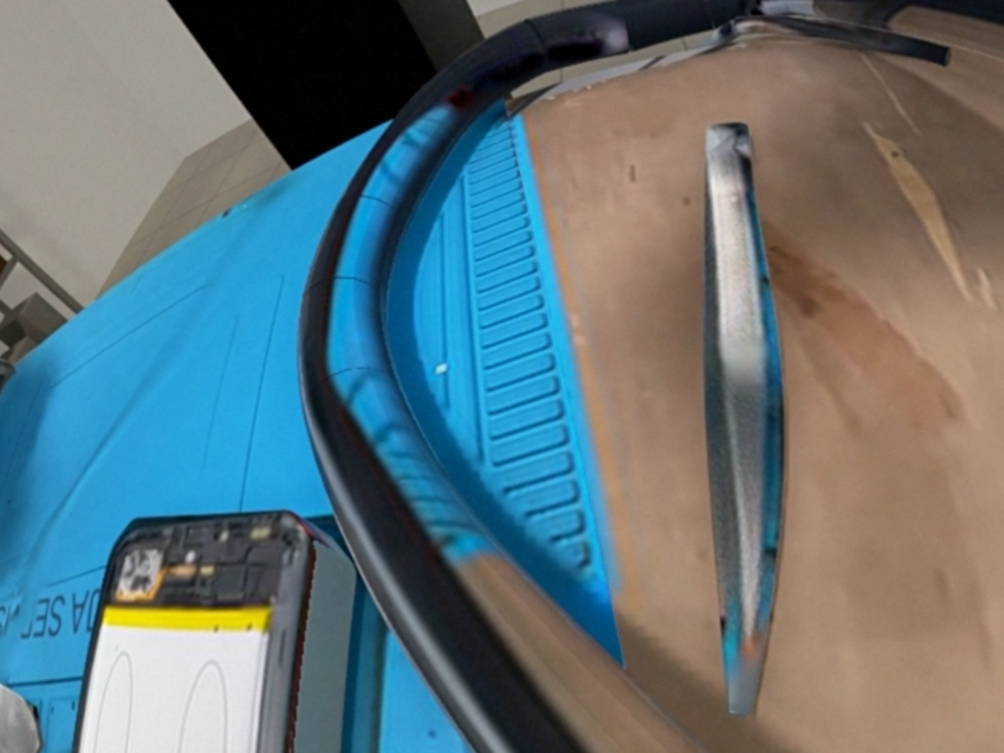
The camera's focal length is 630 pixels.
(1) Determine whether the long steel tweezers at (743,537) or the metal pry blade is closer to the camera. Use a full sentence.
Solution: The long steel tweezers at (743,537) and the metal pry blade differ in depth, and the closer of them is the long steel tweezers.
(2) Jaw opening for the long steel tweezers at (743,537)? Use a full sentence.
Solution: Side to side, the width of the long steel tweezers at (743,537) is about 1.5 centimeters.
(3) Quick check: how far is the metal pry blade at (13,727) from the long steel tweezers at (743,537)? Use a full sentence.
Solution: Going straight from the metal pry blade at (13,727) to the long steel tweezers at (743,537) covers 22.9 centimeters.
